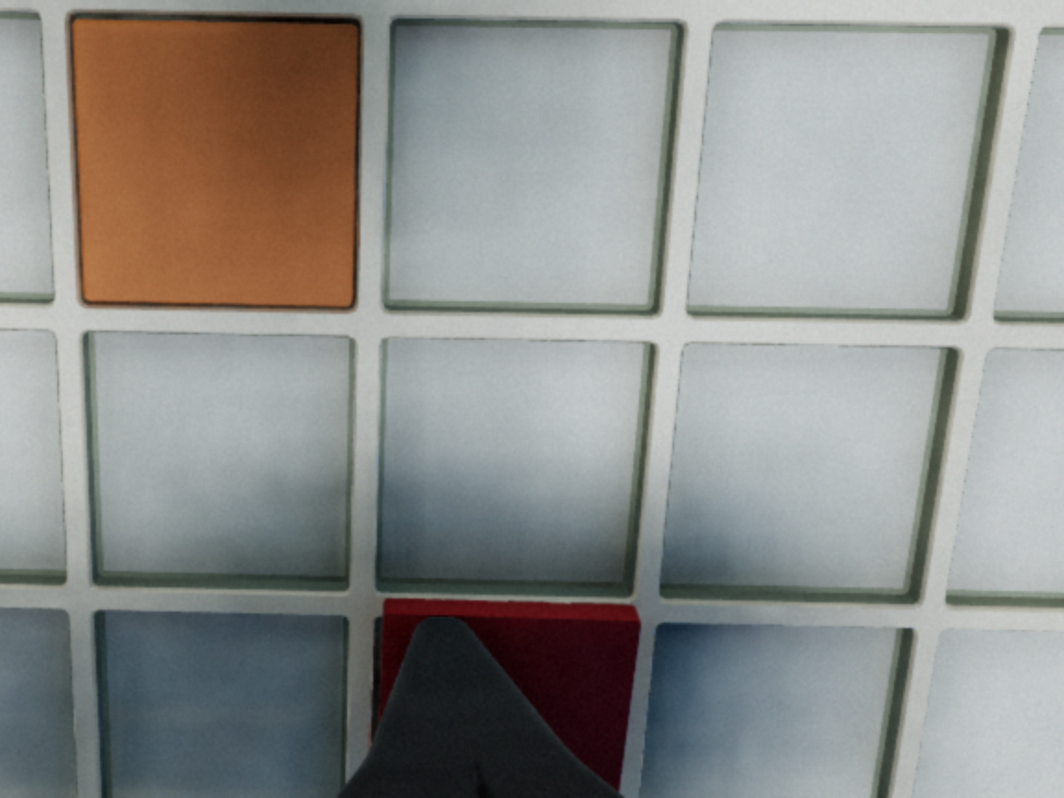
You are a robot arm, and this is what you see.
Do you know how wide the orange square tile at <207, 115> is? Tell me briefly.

The orange square tile at <207, 115> is approximately 2.6 centimetres in width.

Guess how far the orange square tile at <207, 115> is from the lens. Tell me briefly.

The range from the camera to the orange square tile at <207, 115> is 11.1 centimetres.

